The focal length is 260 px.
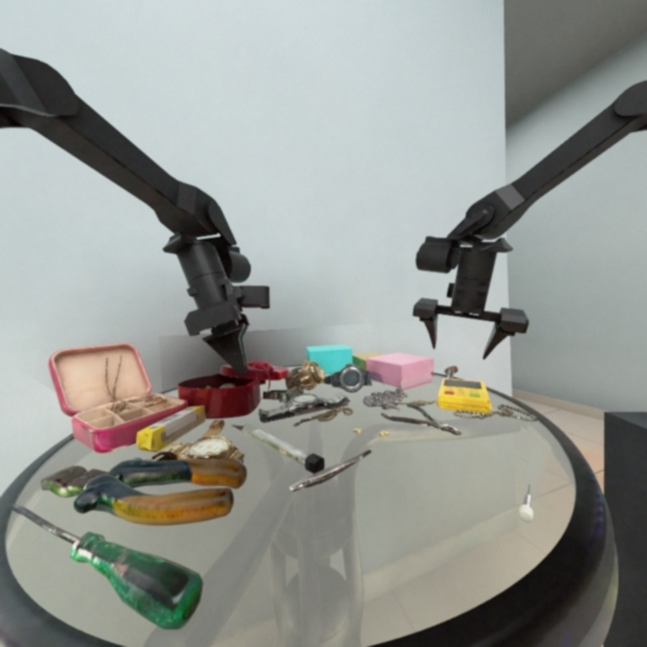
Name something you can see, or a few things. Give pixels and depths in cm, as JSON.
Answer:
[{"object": "green screwdriver", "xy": [157, 577], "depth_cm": 13.2}, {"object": "yellow carton", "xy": [169, 431], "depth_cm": 31.5}, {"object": "black watch", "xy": [350, 382], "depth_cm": 47.7}, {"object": "pink jewelry box", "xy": [88, 372], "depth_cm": 40.3}]

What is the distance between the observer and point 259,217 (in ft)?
2.37

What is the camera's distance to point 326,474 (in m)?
0.23

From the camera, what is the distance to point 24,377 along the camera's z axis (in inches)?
21.66

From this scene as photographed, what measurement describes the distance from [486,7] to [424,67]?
1.459 feet

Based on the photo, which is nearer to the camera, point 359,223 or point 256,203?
point 256,203

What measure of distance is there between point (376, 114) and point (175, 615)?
112.6cm

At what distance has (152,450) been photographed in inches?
11.43

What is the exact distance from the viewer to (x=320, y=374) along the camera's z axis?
1.752 ft

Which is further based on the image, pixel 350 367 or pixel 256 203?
pixel 256 203

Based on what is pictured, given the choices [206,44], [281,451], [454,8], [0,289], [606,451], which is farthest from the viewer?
[454,8]

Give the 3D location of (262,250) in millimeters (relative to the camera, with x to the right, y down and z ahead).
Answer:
(-173, -206, 724)

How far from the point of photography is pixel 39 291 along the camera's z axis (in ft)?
1.83

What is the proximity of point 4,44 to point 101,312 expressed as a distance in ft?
1.91

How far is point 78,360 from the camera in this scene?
40.4cm

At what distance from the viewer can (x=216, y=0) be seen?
670 millimetres

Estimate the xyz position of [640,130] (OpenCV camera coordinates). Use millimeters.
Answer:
(410, -250, 330)

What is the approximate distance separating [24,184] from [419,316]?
0.88 metres
